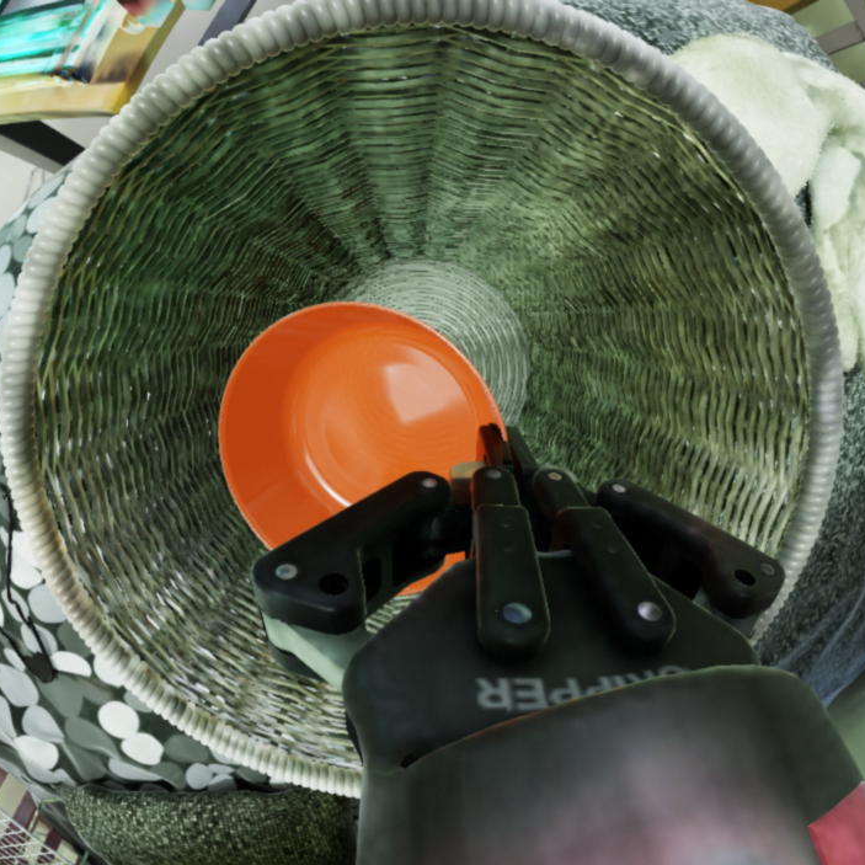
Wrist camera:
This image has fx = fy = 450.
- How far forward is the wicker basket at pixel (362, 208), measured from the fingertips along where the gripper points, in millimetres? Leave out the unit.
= 86
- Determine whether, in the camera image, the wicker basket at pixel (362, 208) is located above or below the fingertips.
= above
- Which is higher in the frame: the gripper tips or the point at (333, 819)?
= the gripper tips
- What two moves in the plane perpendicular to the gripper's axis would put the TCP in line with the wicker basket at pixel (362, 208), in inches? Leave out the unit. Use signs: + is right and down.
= -2.2, -3.7
